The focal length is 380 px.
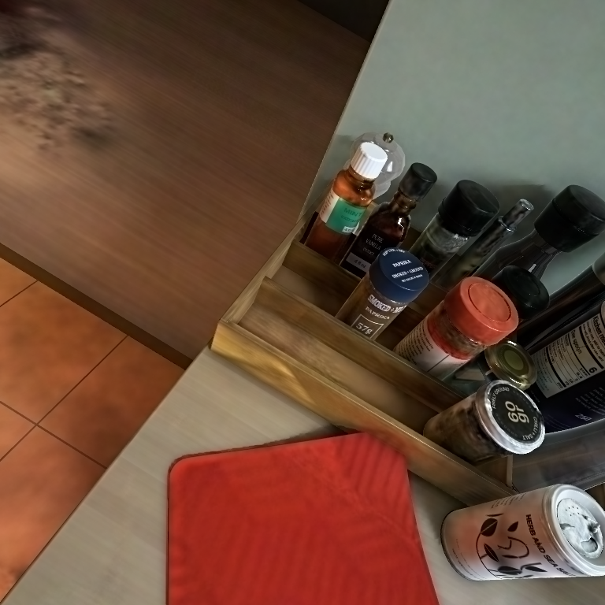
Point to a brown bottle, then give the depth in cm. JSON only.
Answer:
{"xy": [337, 227], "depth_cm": 37.4}

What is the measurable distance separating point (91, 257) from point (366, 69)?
133.6 centimetres

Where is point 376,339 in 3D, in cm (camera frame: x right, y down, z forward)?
(7.8, 3.9, 39.7)

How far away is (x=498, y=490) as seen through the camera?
298 millimetres

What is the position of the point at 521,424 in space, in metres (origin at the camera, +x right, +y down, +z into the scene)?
(0.163, 0.091, 0.283)

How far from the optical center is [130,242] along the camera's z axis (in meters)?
1.52

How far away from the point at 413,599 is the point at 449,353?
7.23 inches

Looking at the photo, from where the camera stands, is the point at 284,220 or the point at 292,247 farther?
the point at 284,220

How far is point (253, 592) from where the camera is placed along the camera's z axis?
246 mm

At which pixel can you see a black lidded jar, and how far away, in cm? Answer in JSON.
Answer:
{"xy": [440, 237], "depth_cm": 39.9}

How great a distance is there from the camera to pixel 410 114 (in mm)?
402

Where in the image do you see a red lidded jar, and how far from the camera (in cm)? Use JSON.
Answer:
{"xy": [428, 345], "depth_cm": 33.5}

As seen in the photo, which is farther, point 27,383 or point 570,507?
point 27,383

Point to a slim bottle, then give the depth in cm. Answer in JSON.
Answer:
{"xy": [453, 275], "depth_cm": 42.5}

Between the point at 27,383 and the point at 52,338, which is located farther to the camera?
the point at 52,338

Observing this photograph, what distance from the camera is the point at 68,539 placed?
0.767 feet

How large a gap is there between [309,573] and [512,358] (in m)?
0.24

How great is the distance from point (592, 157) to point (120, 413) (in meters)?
1.23

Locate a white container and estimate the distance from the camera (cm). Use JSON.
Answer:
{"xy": [489, 551], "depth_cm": 26.5}

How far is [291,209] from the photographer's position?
196.9 centimetres

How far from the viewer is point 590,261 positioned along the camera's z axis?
42.4 cm

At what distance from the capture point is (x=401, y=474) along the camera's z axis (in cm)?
31.6
